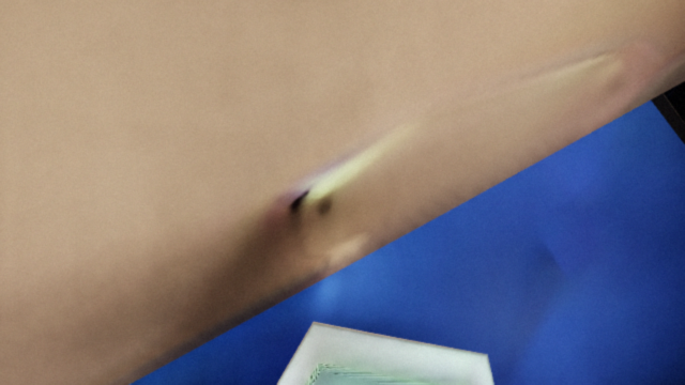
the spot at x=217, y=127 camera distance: 8.1 cm.
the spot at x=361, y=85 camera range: 9.0 cm.
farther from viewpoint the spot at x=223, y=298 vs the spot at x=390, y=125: The spot at x=223, y=298.
